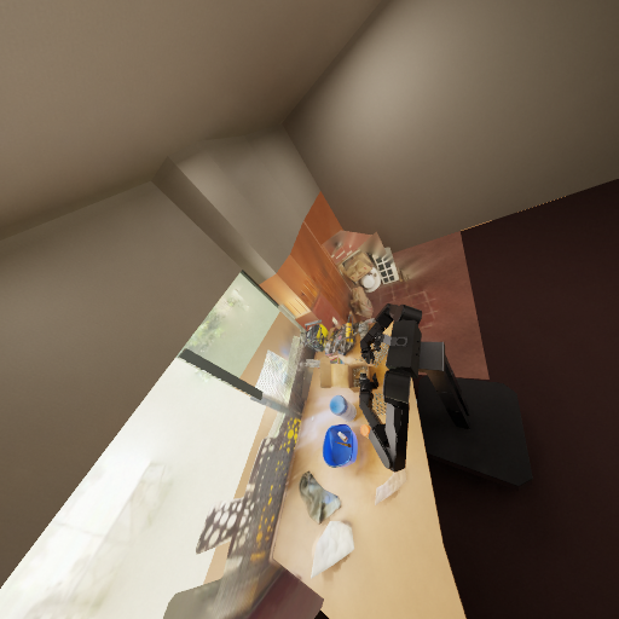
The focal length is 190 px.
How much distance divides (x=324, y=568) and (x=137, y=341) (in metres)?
1.511

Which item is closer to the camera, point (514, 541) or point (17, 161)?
point (17, 161)

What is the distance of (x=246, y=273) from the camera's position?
67.91 inches

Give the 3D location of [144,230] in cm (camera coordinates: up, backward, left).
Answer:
(48.6, -115.7, 101.4)

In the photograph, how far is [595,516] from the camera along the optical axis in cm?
101.7

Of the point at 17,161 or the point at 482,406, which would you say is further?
the point at 482,406

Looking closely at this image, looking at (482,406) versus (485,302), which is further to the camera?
(485,302)

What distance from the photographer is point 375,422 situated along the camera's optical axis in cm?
101.8

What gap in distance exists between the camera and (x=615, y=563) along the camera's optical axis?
0.920 metres

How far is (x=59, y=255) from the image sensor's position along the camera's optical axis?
0.868 m

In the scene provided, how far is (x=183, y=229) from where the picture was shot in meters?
1.346

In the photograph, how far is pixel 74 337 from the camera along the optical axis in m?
0.841

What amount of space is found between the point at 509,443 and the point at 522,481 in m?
0.186

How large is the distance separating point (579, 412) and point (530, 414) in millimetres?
236

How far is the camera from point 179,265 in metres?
1.266

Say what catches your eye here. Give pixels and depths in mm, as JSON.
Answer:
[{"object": "blue plastic tub", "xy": [334, 453], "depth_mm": 1296}, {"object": "brown cardboard box", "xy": [328, 377], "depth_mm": 1526}, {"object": "white crumpled sheet", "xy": [340, 533], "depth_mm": 1013}, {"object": "grey rag", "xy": [313, 501], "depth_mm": 1183}]

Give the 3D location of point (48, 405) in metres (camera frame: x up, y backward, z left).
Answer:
(-0.382, -0.749, 1.036)

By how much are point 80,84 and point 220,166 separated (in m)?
0.978
